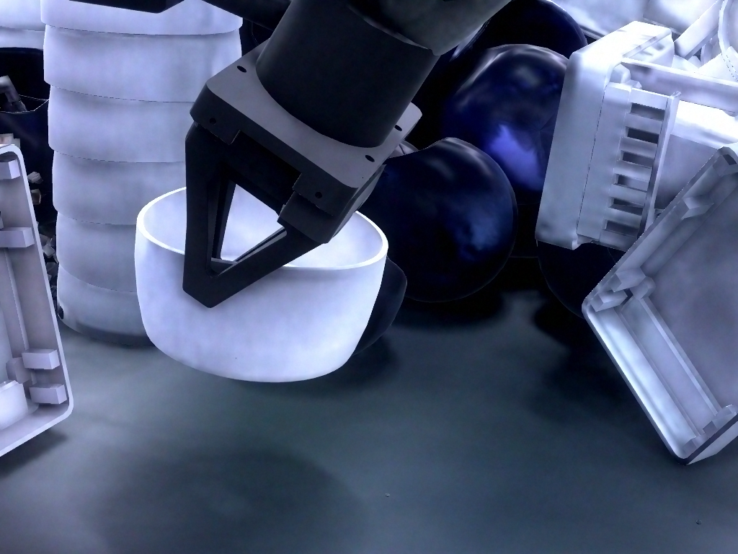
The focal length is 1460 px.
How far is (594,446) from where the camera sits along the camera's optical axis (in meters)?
0.736

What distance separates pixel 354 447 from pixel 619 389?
0.540 ft

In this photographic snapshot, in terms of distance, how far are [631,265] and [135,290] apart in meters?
0.272

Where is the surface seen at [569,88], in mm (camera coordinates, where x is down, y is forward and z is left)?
(-93, 724, -99)

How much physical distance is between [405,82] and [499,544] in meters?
0.228

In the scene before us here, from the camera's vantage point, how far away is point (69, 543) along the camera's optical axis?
63.1 centimetres

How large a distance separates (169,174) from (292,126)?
11.04 inches

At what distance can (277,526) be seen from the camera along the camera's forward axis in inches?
25.67

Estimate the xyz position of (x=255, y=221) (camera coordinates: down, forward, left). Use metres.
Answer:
(-0.026, 0.690, 0.054)

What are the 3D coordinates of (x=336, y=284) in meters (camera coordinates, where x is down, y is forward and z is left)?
(0.003, 0.601, 0.013)

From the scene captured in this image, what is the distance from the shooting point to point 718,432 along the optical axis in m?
0.695

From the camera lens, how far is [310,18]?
0.516 m

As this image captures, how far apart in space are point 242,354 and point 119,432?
0.149 meters

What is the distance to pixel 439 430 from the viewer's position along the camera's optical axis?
29.35 inches

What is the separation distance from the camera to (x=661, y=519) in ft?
2.207

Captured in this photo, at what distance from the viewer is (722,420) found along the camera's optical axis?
2.301 feet

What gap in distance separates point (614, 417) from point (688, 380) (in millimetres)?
53

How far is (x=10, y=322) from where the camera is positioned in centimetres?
71.2

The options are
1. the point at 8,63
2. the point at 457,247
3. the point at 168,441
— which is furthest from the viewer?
the point at 8,63

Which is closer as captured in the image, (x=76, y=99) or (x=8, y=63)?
(x=76, y=99)

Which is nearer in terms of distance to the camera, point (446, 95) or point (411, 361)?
point (411, 361)

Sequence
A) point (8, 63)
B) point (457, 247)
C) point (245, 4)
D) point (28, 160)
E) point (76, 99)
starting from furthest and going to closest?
point (8, 63) → point (28, 160) → point (457, 247) → point (76, 99) → point (245, 4)

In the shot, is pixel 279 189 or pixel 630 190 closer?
pixel 279 189
